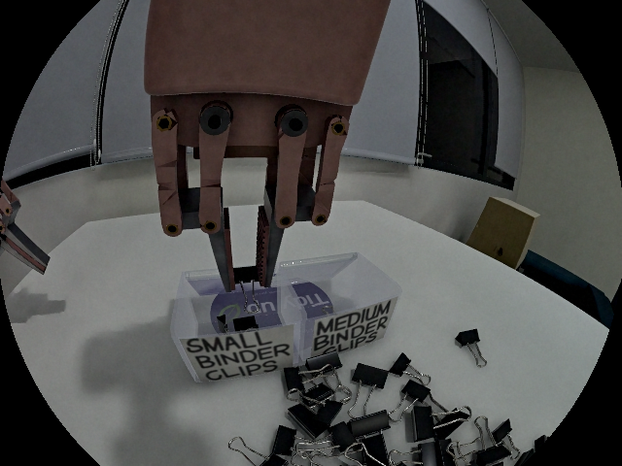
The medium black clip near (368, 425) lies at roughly 9 cm from the camera.
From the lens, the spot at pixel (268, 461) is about 7 cm away.
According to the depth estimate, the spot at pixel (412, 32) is 55 cm from the camera.
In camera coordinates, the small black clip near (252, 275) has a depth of 15 cm.
